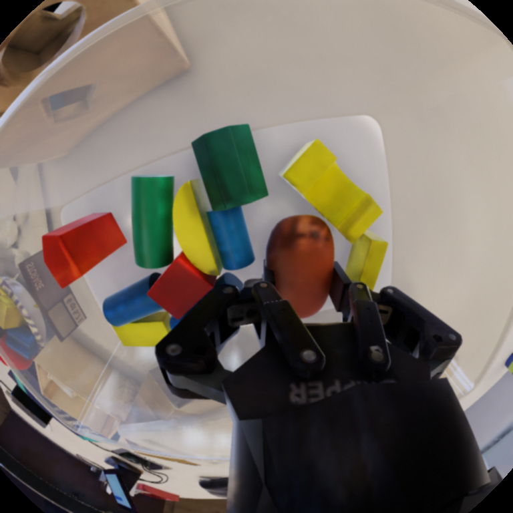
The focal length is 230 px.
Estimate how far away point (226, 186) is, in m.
0.12
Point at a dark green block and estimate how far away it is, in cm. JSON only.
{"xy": [230, 144], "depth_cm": 10.8}
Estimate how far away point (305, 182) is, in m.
0.12
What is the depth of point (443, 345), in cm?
7.2
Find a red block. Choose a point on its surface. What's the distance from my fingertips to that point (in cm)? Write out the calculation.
Where the fingertips would meet: pixel (299, 269), depth ≈ 17.1 cm
Red block: pixel (182, 295), depth ≈ 14.7 cm
Ahead = object depth - fingertip depth = 14.7 - 17.1 = -2.4 cm
Right of the fingertips ≈ -8.2 cm
Down from the fingertips ≈ 1.6 cm
Total distance = sqrt(ahead^2 + right^2 + down^2) = sqrt((-2.4)^2 + (-8.2)^2 + 1.6^2) = 8.7 cm
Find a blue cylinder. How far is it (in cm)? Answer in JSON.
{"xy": [126, 307], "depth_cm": 15.5}
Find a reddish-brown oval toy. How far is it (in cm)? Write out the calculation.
Pixel: (295, 270)
Edge pixels: (265, 266), (333, 266)
Apparent size = 333 - 265 = 68 px
Real size ≈ 4.6 cm
Distance = focal length * real size / apparent size = 230 * 4.6 / 68 = 15.6 cm
